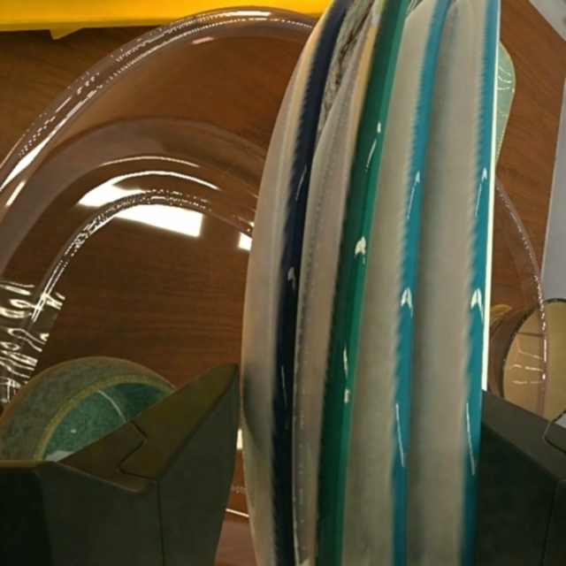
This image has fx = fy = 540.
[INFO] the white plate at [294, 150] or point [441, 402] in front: point [441, 402]
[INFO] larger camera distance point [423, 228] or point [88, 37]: point [88, 37]
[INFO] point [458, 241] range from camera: 3.0 in
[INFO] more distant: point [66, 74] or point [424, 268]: point [66, 74]
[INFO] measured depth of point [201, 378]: 3.8 in
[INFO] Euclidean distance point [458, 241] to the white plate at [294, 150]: 1.5 in
